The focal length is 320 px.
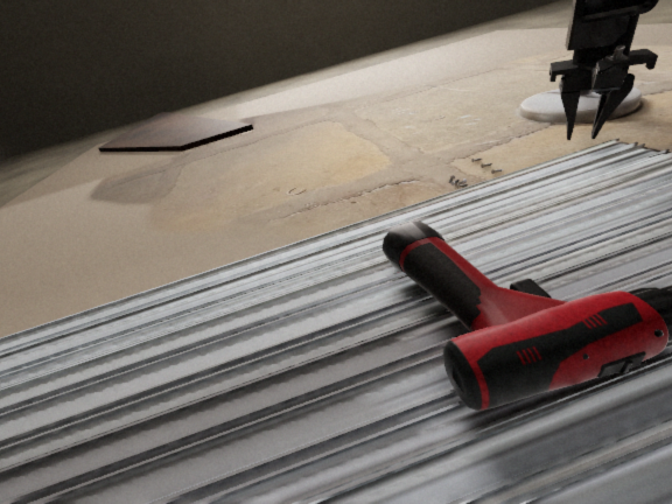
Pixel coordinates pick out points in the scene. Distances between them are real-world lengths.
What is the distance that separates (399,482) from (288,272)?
23.1 centimetres

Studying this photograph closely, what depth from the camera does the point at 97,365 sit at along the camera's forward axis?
0.305 metres

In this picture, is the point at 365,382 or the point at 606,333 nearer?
the point at 606,333

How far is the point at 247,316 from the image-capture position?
0.319 m

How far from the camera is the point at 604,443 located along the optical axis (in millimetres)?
177

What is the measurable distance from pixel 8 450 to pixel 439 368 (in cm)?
35.0

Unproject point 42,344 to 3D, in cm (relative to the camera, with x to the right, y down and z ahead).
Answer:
(-33.4, 10.6, 34.8)

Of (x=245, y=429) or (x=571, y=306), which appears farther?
(x=245, y=429)

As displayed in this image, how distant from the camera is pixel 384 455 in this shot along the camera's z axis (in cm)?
19.6

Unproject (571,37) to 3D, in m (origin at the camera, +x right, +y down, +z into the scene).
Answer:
(0.290, -0.265, 0.401)

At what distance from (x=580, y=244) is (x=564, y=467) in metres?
0.212

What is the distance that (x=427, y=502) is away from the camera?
0.570 feet

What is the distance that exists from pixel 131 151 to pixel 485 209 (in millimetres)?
1523

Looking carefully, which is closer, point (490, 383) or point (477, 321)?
point (490, 383)

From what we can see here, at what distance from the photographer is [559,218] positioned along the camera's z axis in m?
0.340

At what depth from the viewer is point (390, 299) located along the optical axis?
0.300 metres

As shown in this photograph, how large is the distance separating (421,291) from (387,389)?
0.104 m

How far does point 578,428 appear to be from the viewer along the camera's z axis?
0.188 metres

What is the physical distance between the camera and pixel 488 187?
42.8 centimetres

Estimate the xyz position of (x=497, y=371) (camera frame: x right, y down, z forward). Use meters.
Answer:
(0.092, 0.068, 0.183)

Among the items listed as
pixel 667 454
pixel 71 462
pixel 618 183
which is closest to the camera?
pixel 667 454

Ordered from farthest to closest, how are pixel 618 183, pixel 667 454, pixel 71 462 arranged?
1. pixel 618 183
2. pixel 71 462
3. pixel 667 454

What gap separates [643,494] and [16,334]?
22.72 inches
